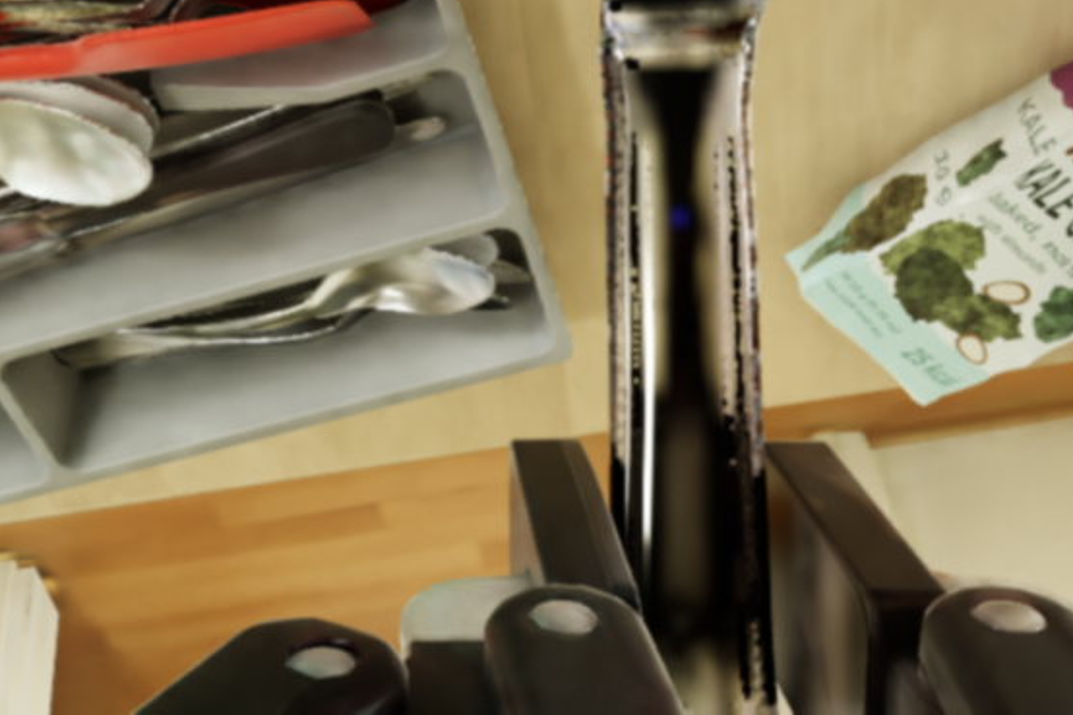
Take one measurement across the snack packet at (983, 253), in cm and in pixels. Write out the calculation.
Physical span ≈ 8.7 cm
Edge pixels: (922, 143), (1041, 356)
Span in the image = √((1041 - 922)² + (356 - 143)²) = 244 px
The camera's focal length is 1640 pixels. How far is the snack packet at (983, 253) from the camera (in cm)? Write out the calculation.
Distance from the camera = focal length × physical span / span in the image = 1640 × 8.7 / 244 = 58.5 cm
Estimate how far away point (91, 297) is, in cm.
54.3
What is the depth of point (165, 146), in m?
0.521
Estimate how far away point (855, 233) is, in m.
0.540
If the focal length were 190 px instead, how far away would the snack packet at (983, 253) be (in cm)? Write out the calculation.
Distance from the camera = focal length × physical span / span in the image = 190 × 8.7 / 244 = 6.8 cm
